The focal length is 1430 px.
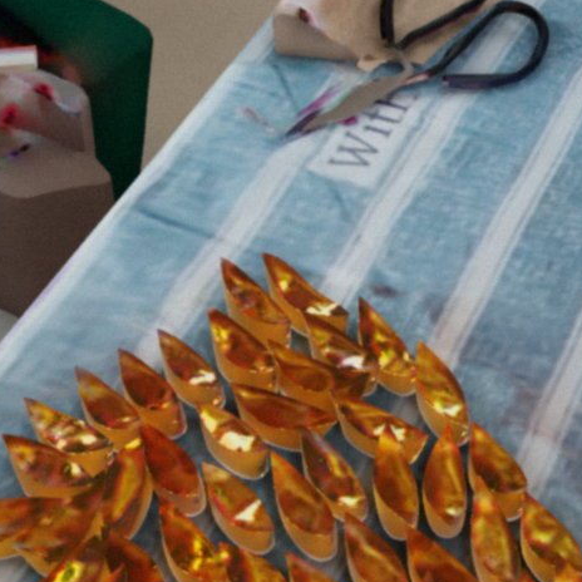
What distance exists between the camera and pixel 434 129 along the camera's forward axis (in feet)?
3.13

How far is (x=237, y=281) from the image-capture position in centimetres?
83.9

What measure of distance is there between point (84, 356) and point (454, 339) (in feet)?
0.71

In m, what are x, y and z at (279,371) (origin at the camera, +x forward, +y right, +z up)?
(0.805, -0.007, -0.046)

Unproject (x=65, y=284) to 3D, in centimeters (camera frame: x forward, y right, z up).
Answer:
(88.4, -13.7, 0.4)

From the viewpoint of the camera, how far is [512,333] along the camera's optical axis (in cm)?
83.9

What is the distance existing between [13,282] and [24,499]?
68.2cm

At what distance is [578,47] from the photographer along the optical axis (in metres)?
1.00

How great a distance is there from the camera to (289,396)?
812mm

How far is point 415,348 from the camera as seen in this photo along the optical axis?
836 mm

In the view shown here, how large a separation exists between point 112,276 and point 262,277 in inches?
3.64

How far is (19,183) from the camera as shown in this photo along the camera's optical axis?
1299mm

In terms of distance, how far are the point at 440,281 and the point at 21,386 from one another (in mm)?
256

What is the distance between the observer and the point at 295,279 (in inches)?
33.19

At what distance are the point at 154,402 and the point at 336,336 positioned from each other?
10.9 centimetres

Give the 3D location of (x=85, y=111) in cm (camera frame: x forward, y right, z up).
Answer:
(131.8, -18.5, 16.2)

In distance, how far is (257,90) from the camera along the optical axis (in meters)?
0.99
